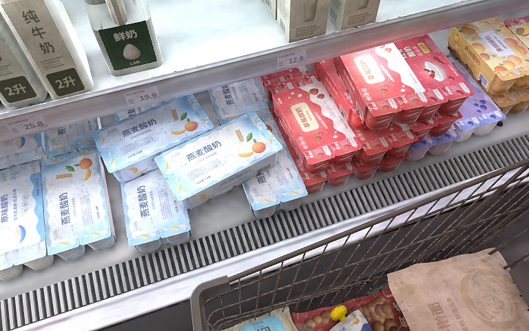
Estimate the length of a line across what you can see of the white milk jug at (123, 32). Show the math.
True size ~ 9.2 cm
Opposite edges: (96, 40), (153, 25)
Apparent size = sqrt((153 - 96)**2 + (40 - 25)**2) = 59 px
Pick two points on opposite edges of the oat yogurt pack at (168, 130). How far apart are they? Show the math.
True size ~ 24.3 cm
Opposite edges: (103, 160), (206, 114)
Apparent size = sqrt((206 - 103)**2 + (160 - 114)**2) = 113 px
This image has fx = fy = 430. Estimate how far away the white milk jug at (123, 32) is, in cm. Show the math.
Distance from the camera = focal length * true size / apparent size = 430 * 9.2 / 59 = 67.1 cm
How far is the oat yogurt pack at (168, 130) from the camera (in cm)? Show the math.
Distance from the camera = focal length * true size / apparent size = 430 * 24.3 / 113 = 92.5 cm
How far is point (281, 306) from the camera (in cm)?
82.5
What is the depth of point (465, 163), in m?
1.047
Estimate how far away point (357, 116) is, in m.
0.893
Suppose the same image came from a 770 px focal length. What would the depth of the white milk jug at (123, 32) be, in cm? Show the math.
Distance from the camera = focal length * true size / apparent size = 770 * 9.2 / 59 = 120.1 cm
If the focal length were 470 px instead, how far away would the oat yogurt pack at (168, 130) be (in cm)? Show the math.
Distance from the camera = focal length * true size / apparent size = 470 * 24.3 / 113 = 101.1 cm
